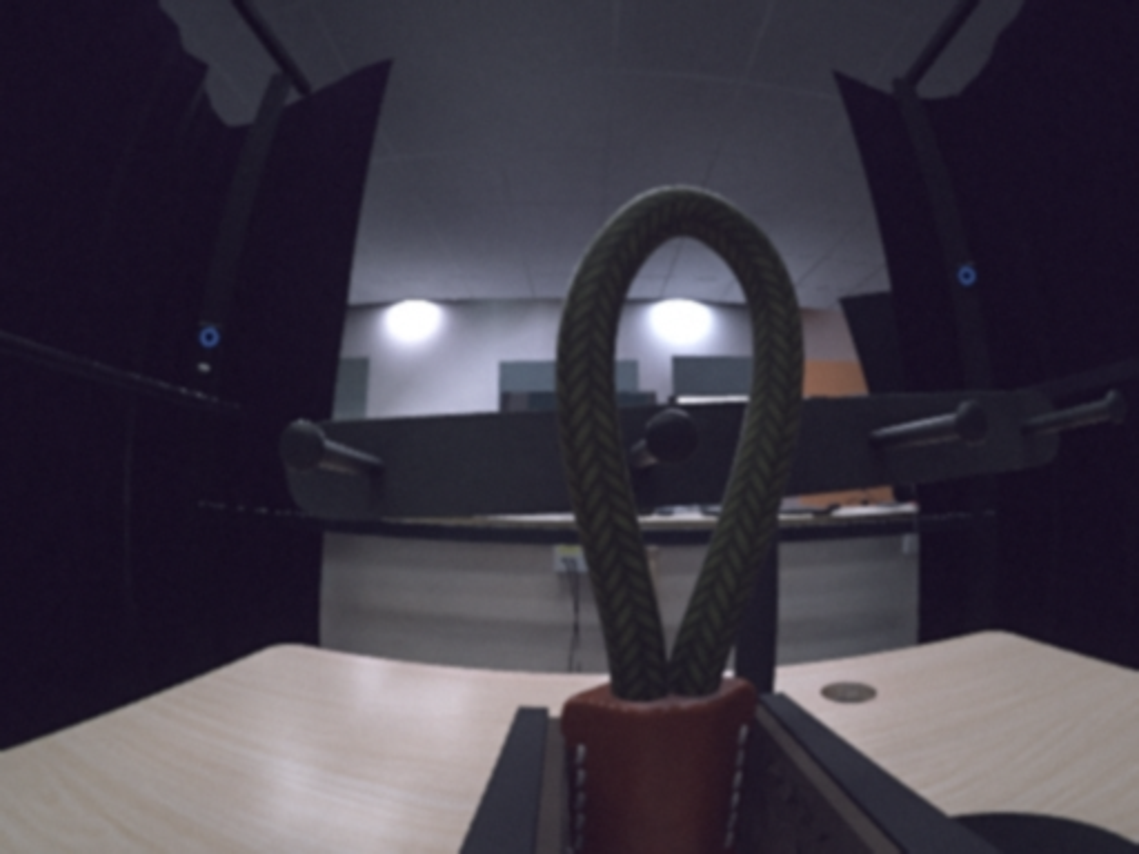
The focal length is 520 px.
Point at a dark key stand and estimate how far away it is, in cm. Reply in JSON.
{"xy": [446, 463], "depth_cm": 12.3}
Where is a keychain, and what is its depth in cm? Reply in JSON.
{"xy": [637, 750], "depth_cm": 5.1}
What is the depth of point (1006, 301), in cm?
118.8
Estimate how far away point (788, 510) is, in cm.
154.3
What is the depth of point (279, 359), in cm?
130.2
